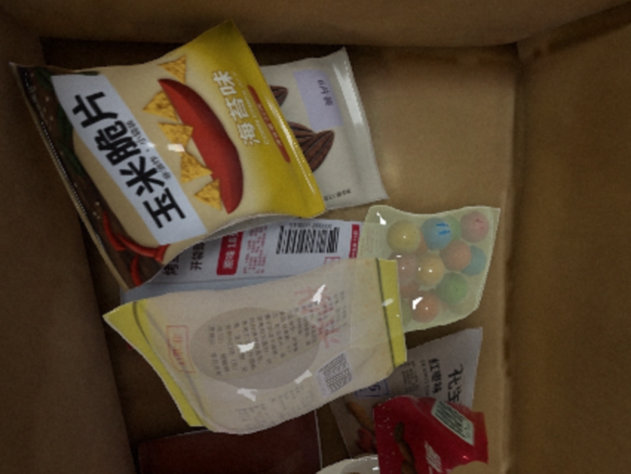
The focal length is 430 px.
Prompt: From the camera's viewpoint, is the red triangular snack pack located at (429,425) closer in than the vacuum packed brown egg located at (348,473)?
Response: yep

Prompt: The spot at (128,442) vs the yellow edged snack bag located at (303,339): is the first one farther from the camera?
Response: yep

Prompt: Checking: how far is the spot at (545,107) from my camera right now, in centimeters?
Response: 24.0 cm or so.

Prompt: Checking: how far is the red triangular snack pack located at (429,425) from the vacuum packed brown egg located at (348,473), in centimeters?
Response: Estimated: 6.5 cm.

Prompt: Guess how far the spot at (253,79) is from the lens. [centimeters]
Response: Somewhere near 19.1 cm.

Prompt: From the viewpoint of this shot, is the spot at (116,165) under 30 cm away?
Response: yep

